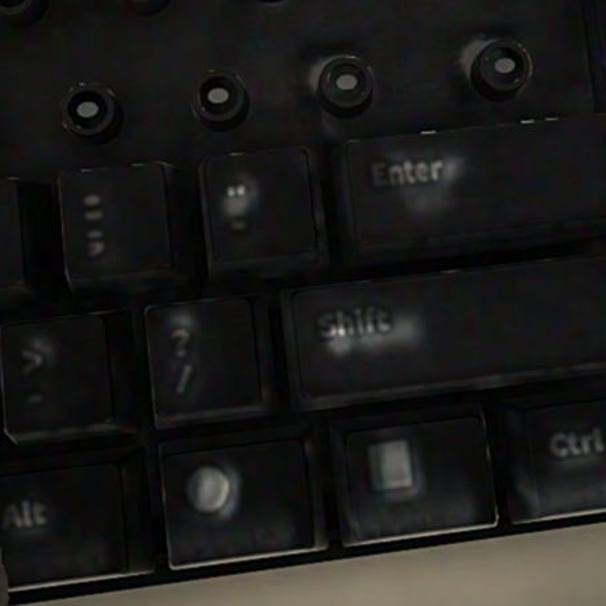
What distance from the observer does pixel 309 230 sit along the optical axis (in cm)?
10.9

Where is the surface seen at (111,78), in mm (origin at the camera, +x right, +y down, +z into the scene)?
(-30, -34, 124)

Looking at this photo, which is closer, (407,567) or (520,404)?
(520,404)

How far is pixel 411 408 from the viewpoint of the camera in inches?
4.95

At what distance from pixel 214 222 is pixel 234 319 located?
1.3 cm

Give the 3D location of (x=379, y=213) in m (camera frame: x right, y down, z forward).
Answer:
(0.010, -0.012, 0.109)

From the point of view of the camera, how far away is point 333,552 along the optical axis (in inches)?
4.73

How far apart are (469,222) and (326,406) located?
3.2cm

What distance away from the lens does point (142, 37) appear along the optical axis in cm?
12.3

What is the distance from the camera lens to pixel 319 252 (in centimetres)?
11.1

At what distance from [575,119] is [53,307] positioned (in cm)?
8.1

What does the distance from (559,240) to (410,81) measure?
34 millimetres

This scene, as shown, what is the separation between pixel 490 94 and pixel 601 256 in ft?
0.10

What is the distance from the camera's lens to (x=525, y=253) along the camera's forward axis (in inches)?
4.92

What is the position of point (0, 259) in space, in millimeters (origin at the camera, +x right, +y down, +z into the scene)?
(-40, -6, 109)

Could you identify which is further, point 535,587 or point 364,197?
point 535,587

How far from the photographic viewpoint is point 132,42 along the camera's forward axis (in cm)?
12.3

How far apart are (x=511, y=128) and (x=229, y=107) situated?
1.69 inches

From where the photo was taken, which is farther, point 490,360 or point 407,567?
point 407,567

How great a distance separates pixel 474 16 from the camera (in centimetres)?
12.4

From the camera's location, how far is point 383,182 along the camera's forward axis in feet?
0.36
